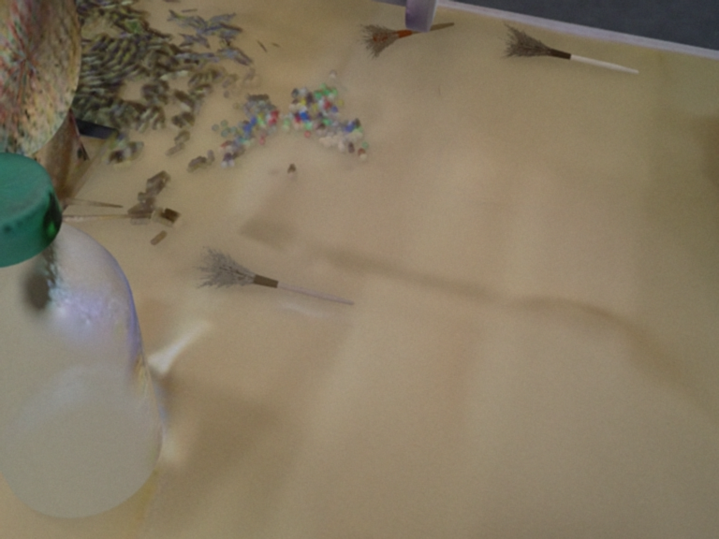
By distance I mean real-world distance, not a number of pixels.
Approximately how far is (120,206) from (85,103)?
93mm

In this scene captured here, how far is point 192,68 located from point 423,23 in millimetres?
266

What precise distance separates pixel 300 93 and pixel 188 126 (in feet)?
0.241

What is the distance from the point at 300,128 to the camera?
18.25 inches

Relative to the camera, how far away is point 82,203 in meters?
0.410

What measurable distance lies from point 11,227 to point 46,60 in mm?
168

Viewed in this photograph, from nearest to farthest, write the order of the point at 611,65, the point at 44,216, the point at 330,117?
1. the point at 44,216
2. the point at 330,117
3. the point at 611,65

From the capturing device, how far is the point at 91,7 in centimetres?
53.1

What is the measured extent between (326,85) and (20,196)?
11.68 inches

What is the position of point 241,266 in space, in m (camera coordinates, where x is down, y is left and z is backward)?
(-0.002, 0.058, -0.382)

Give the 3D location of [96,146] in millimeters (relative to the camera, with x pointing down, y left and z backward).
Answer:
(-68, 145, -432)

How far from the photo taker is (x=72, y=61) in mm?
371

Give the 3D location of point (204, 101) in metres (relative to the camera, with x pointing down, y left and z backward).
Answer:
(-0.103, 0.095, -0.475)

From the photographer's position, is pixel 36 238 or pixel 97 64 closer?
pixel 36 238

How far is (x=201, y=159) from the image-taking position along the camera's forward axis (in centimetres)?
43.8

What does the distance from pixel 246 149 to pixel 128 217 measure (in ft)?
0.267

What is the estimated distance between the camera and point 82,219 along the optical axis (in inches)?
15.83

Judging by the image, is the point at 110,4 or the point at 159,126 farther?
the point at 110,4

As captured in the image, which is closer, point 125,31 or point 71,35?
point 71,35

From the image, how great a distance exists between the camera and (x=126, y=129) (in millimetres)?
451

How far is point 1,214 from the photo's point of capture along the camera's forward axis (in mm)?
213

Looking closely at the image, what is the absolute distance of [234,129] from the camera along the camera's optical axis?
45.8 centimetres

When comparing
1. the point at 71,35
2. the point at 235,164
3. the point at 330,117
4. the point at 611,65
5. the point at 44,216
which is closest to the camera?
the point at 44,216
